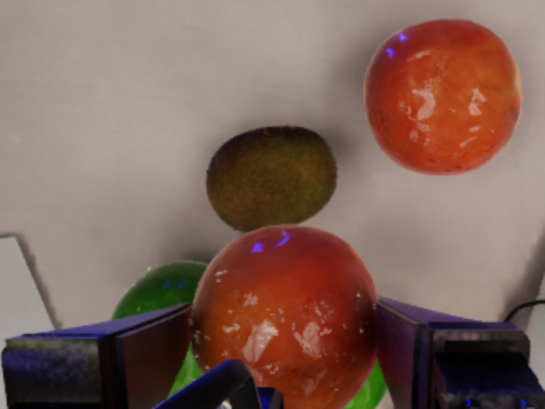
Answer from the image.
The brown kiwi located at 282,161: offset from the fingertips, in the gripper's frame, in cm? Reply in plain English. The hand-frame displacement from the fingertips to the brown kiwi located at 282,161 is 0.6 cm left, 5.5 cm up and 4.8 cm forward.
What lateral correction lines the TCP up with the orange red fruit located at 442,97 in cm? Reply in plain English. In the left-right direction, the orange red fruit located at 442,97 is displaced from the claw by 6.5 cm right.
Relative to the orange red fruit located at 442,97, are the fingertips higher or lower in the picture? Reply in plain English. In the picture, the fingertips appear lower than the orange red fruit located at 442,97.
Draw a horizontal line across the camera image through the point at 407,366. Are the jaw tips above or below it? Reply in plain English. The jaw tips appear above the point at 407,366 in the camera image.
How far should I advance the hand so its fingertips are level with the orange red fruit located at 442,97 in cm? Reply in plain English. Along the tool axis, the orange red fruit located at 442,97 sits beyond the tool tip by 1.6 cm.
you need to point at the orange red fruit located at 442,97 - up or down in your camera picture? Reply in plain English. In my own camera frame, to point at the orange red fruit located at 442,97 I have to go up.
